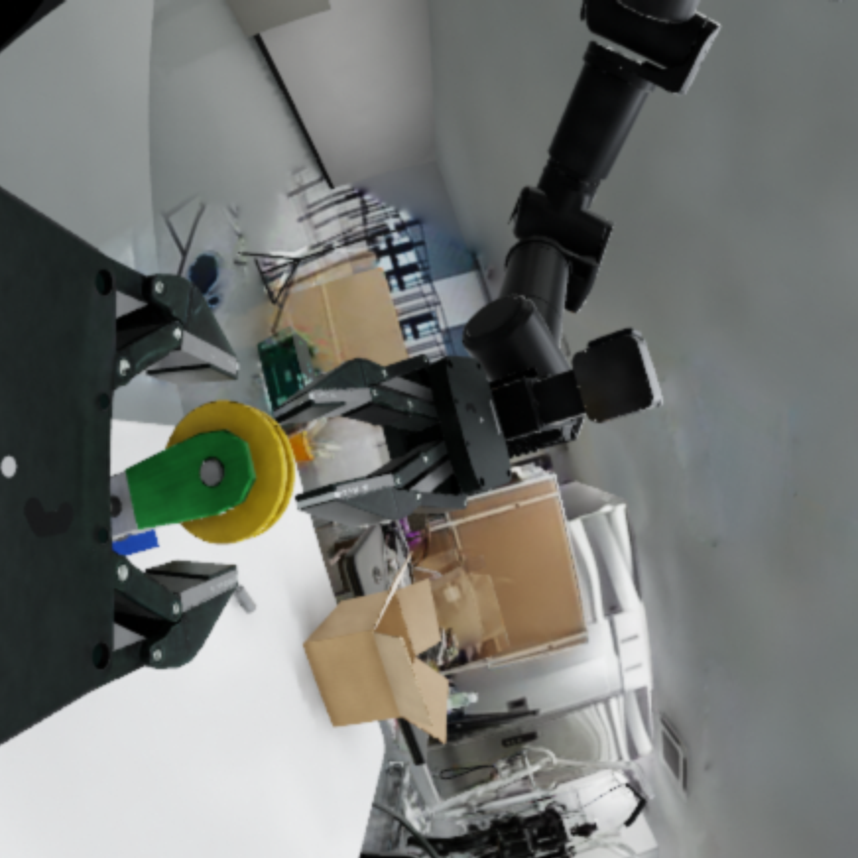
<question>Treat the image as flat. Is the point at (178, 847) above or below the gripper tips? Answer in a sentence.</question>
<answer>In the image, the point at (178, 847) is below the gripper tips.</answer>
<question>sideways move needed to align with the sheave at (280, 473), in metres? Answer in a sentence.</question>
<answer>Seen from the wrist camera, the sheave at (280, 473) is offset from the fingertips by 0.03 m right.</answer>
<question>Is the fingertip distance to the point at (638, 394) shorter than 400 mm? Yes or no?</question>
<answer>Yes</answer>
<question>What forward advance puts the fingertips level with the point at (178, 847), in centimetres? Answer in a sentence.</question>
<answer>Along the tool axis, the point at (178, 847) sits beyond the tool tip by 6 cm.</answer>
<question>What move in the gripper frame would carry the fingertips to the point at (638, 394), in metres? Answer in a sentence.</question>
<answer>In the end effector's own frame, reaching the point at (638, 394) takes a move of 0.19 m right, 0.04 m up and 0.08 m forward.</answer>
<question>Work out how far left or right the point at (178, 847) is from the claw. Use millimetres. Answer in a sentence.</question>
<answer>The sideways correction needed to align the end effector with the point at (178, 847) is 102 mm left.</answer>
